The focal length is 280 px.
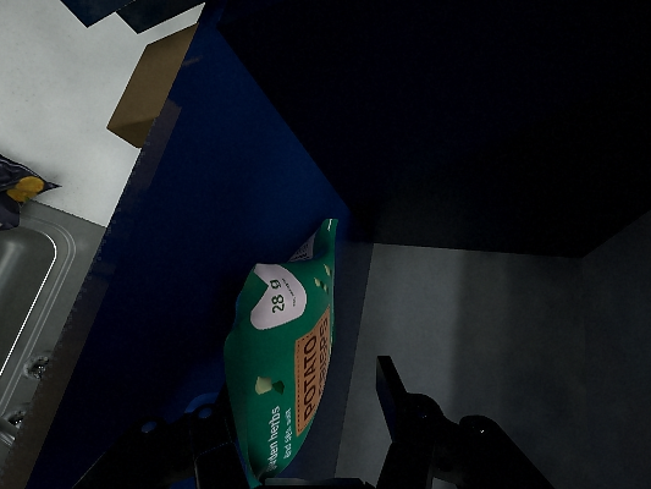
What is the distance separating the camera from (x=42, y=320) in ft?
1.814

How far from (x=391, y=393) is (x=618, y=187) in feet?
0.692

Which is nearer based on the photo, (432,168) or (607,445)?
(432,168)

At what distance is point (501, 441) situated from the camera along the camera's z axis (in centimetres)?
9.5

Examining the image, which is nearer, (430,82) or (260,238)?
(430,82)

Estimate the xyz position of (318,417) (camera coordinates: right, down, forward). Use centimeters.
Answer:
(-0.9, 17.8, 28.4)

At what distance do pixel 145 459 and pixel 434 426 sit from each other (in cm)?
9.9

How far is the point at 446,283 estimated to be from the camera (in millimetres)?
365

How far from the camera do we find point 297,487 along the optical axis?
0.264ft

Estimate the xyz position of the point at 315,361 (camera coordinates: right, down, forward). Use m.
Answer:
(-0.006, 0.067, 0.158)

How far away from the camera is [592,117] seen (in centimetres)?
14.7

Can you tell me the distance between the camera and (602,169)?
0.181m

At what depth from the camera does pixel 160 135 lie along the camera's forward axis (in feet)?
0.403

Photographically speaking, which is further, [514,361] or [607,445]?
[514,361]

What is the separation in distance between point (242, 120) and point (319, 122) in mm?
55

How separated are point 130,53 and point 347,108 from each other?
80.6cm

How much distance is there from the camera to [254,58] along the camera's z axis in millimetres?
150
